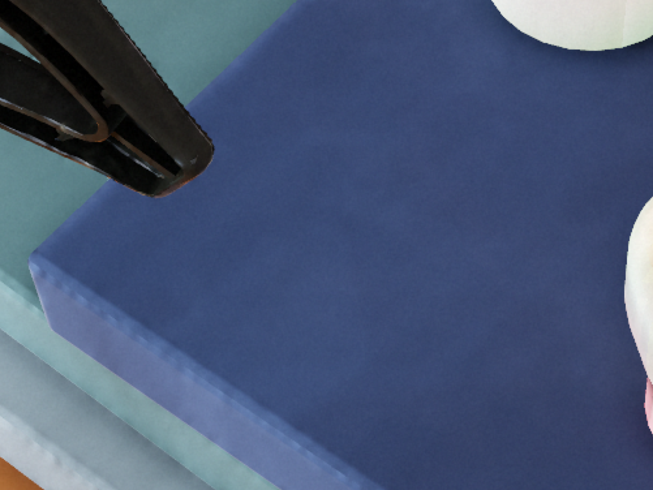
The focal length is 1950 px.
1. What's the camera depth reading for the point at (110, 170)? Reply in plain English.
The camera is 272 mm from the point at (110, 170).
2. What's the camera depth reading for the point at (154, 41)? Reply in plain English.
The camera is 423 mm from the point at (154, 41).
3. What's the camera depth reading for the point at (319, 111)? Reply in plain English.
The camera is 375 mm from the point at (319, 111).
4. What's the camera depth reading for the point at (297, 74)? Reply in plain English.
The camera is 381 mm from the point at (297, 74).
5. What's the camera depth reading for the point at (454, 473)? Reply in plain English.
The camera is 327 mm from the point at (454, 473).
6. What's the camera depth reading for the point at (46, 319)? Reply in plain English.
The camera is 384 mm from the point at (46, 319).
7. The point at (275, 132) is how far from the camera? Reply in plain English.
It's 373 mm away.
